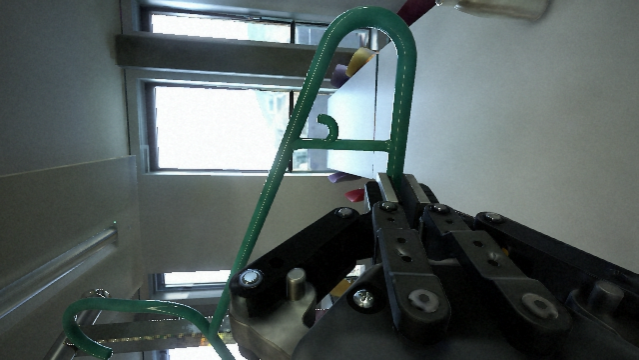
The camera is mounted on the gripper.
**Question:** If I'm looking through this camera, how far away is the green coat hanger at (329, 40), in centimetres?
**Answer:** The green coat hanger at (329, 40) sits about 13.2cm away.

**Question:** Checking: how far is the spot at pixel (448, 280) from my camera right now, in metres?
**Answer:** Maybe 0.085m.

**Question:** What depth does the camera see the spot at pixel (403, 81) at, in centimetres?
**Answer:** Maybe 13.7cm.

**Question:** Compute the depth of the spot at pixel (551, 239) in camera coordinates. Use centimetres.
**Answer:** Depth: 10.3cm.

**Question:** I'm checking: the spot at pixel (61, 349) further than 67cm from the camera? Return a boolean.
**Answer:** False

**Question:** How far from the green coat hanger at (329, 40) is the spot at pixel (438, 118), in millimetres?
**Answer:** Approximately 1090mm.

